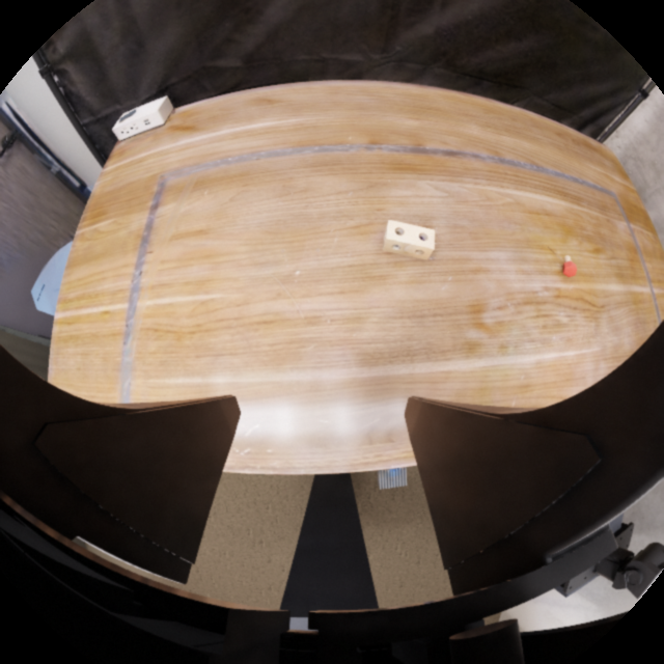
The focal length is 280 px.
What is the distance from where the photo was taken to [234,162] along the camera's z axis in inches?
15.30

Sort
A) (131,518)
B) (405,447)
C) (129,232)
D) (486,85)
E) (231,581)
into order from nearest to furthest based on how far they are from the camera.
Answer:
(131,518), (405,447), (129,232), (486,85), (231,581)

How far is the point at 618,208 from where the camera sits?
38.8 cm

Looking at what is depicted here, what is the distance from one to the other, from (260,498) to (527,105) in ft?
5.59

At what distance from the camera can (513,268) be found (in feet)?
1.12

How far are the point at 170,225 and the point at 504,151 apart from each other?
0.62m

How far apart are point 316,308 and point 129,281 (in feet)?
0.96

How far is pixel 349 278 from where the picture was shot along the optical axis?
33.8 centimetres

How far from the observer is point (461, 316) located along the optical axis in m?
0.33

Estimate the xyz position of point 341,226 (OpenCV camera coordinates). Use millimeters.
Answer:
(13, -140, 355)

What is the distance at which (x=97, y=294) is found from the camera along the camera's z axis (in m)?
0.34

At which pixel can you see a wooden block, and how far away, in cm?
(399,239), 31.7 cm

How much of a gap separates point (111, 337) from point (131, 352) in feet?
0.17

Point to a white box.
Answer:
(157,111)

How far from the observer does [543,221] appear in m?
0.36

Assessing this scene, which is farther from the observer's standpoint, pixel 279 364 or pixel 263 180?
pixel 263 180

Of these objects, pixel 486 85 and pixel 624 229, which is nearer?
pixel 624 229

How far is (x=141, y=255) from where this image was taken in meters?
0.35

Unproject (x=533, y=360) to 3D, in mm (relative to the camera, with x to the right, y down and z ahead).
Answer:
(274, 39, 313)
